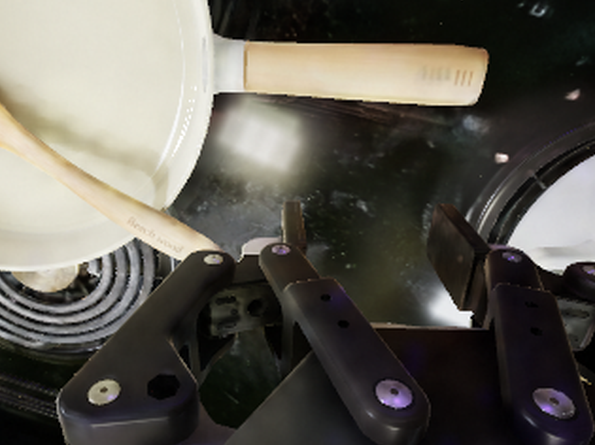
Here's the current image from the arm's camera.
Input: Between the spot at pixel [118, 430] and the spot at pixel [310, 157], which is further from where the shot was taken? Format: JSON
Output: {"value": "spot at pixel [310, 157]"}
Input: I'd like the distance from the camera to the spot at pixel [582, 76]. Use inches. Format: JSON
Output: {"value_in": 12.8}
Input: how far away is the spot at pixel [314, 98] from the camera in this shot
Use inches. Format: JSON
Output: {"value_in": 12.6}
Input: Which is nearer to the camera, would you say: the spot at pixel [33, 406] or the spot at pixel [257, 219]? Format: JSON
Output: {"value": "spot at pixel [257, 219]"}
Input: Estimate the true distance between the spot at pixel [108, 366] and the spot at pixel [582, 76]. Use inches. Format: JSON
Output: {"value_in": 14.3}
